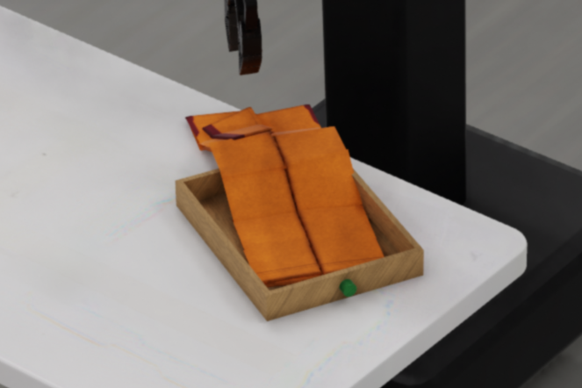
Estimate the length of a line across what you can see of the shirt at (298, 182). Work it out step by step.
Actual size ≈ 16.7 cm
Edges: (229, 206), (351, 164)
Apparent size = sqrt((351 - 229)^2 + (206 - 164)^2) = 129 px
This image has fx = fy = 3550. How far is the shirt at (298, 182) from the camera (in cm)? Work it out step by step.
Distance from the camera = focal length * actual size / apparent size = 3550 * 16.7 / 129 = 459.6 cm
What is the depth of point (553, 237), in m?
5.266
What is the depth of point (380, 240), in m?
4.449
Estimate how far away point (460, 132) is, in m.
5.254
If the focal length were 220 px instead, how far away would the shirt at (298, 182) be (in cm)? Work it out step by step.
Distance from the camera = focal length * actual size / apparent size = 220 * 16.7 / 129 = 28.5 cm
